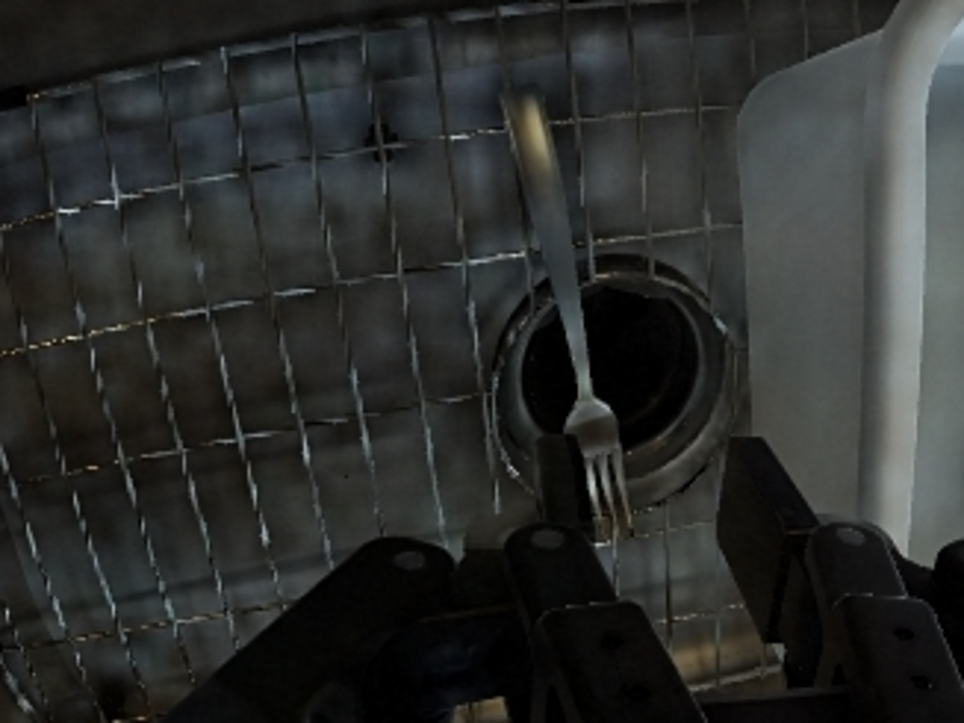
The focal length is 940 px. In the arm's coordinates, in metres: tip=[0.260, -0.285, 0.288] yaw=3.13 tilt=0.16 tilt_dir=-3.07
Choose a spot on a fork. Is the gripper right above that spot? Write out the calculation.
Fork: pixel (588, 417)
Going straight down, the gripper lands at: (458, 232)
Offset right in the picture ≈ 0.052 m
Offset up in the picture ≈ -0.073 m
Picture right, in the arm's axes = (cos(yaw), sin(yaw)) = (cos(3.13), sin(3.13)) = (-1.000, 0.012)
Picture up, in the arm's axes = (-sin(yaw), cos(yaw)) = (-0.012, -1.000)
Move = offset right × picture right + offset up × picture up = 0.052 × (-1.000, 0.012) + (-0.073) × (-0.012, -1.000) = (-0.051, 0.074) m
New position = tip + move = (0.260, -0.285) + (-0.051, 0.074) = (0.209, -0.211) m
Distance to move = √((-0.051)² + 0.074²) = 0.090 m
Lined up (within 0.02 m)? 0.090 ≥ 0.02, so no
